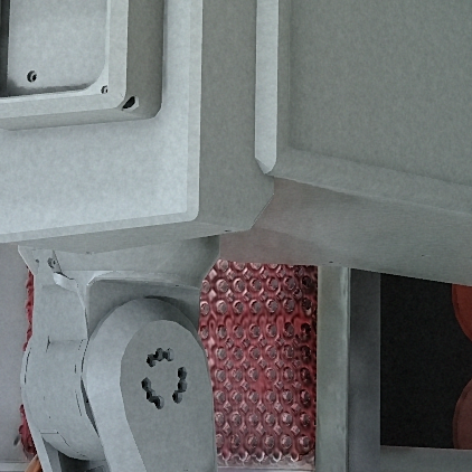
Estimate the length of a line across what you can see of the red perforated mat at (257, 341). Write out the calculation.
Real size ~ 19.8 cm
Edge pixels: (256, 459), (258, 268)
Size in pixels = sqrt((258 - 256)**2 + (459 - 268)**2) = 191 px
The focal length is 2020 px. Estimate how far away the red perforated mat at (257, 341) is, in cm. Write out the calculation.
Distance from the camera = focal length * real size / size in pixels = 2020 * 19.8 / 191 = 209.4 cm
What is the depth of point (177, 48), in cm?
128.6
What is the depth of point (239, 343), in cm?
213.0
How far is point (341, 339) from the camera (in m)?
2.027
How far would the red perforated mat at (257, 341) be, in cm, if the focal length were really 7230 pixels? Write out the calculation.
Distance from the camera = focal length * real size / size in pixels = 7230 * 19.8 / 191 = 749.5 cm
